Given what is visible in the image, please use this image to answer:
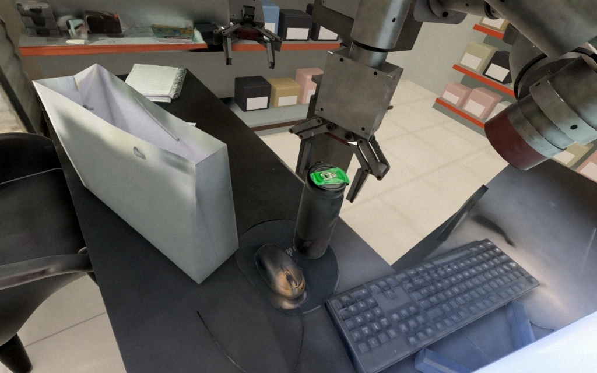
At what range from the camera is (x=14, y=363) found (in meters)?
0.856

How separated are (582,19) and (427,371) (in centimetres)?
46.4

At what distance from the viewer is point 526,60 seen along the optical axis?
0.359m

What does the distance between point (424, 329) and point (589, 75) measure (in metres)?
0.391

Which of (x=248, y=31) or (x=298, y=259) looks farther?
(x=248, y=31)

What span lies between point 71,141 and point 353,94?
48.2cm

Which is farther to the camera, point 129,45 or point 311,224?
point 129,45

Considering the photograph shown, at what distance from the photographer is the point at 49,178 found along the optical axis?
3.133 ft

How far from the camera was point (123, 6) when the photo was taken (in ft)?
5.269

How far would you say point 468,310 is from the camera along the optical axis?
0.499m

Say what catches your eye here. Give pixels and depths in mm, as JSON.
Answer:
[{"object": "computer keyboard", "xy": [475, 289], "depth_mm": 535}, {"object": "grey paper gift bag", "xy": [111, 154], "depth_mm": 434}, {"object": "black tumbler", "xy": [305, 243], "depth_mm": 520}, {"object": "computer mouse", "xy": [278, 271], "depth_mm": 485}]

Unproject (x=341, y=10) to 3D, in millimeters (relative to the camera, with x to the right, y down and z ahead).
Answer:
(118, -479, 768)

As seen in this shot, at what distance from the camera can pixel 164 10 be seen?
1.717m

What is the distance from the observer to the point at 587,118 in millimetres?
268

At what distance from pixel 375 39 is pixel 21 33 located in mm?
1880

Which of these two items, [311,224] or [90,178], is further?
[90,178]

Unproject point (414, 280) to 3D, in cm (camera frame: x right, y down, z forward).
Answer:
(21.5, 17.4, 52.7)

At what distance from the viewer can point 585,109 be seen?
0.266m
